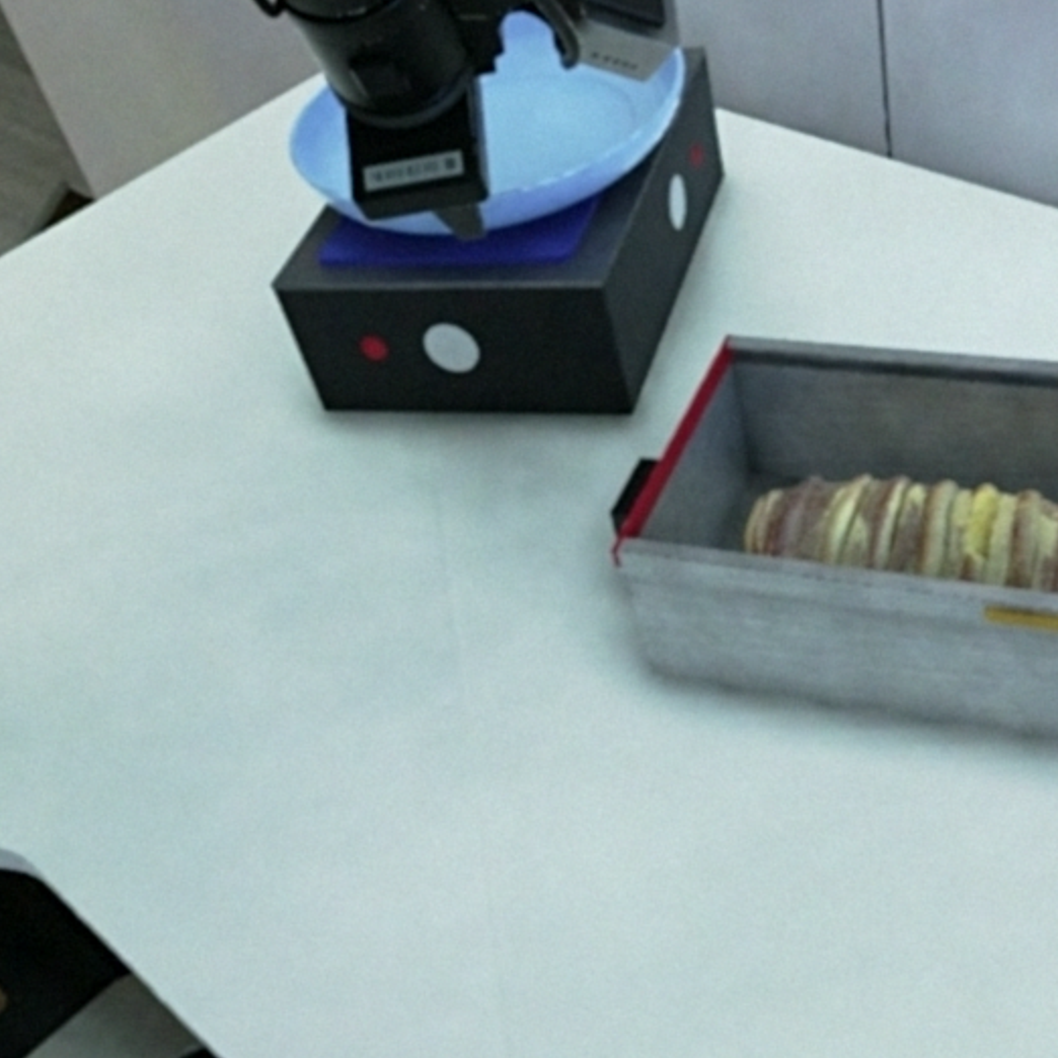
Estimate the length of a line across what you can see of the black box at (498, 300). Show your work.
True size: about 23.4 cm
Edges: (312, 381), (713, 207)
Size in pixels = sqrt((713 - 312)^2 + (381 - 207)^2) = 437 px
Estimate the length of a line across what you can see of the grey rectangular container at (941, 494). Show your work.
True size: about 14.4 cm
Edges: (906, 713), (964, 352)
Size in pixels = sqrt((964 - 906)^2 + (713 - 352)^2) = 366 px
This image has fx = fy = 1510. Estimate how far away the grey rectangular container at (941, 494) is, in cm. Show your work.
Distance from the camera = focal length * true size / size in pixels = 1510 * 14.4 / 366 = 59.4 cm
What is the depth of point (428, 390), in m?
0.731
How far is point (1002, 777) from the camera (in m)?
0.540
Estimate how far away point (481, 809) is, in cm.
56.9
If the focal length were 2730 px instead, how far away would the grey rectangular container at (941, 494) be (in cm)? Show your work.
Distance from the camera = focal length * true size / size in pixels = 2730 * 14.4 / 366 = 107.4 cm
